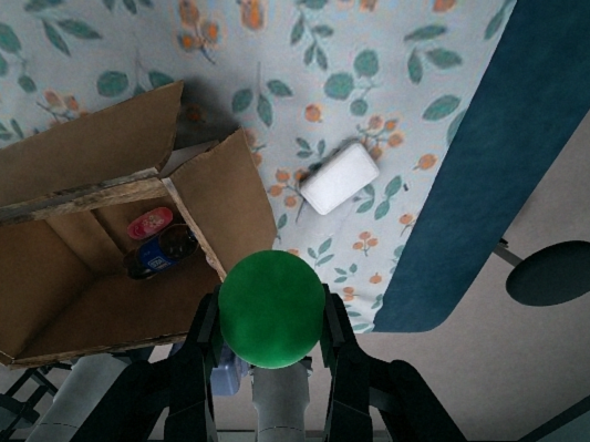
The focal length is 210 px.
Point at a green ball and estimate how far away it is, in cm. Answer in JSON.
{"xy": [258, 301], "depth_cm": 9.4}
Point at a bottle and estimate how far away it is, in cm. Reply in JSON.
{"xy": [144, 259], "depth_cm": 32.8}
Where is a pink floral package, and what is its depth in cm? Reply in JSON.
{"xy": [140, 230], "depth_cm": 32.7}
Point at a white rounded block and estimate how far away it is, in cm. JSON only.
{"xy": [345, 172], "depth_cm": 30.0}
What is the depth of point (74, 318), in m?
0.328
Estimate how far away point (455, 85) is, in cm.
26.5
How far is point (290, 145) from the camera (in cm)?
30.2
